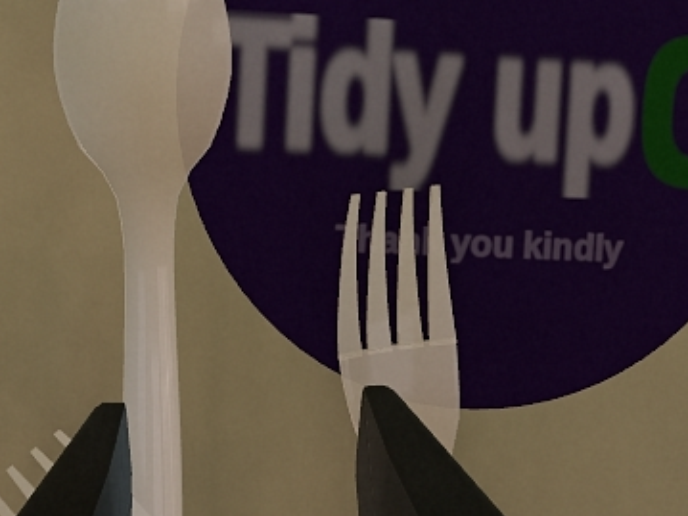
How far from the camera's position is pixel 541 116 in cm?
20.0

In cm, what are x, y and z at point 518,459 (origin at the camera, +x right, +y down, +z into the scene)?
(3.4, 3.9, 20.5)

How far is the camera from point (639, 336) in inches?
8.22

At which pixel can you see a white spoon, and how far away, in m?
(135,73), 0.180 m

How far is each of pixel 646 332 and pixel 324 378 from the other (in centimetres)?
6.5

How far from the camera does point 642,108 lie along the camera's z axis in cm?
20.5

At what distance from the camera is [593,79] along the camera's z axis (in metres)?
0.202

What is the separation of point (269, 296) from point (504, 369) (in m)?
0.049

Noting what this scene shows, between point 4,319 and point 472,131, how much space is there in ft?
0.313

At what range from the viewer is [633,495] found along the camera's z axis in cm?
21.2

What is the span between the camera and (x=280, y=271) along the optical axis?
0.191 metres

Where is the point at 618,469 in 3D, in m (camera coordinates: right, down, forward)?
(0.054, 0.042, 0.210)

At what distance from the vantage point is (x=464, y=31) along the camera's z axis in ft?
0.640

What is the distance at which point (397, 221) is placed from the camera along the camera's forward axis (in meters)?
0.195
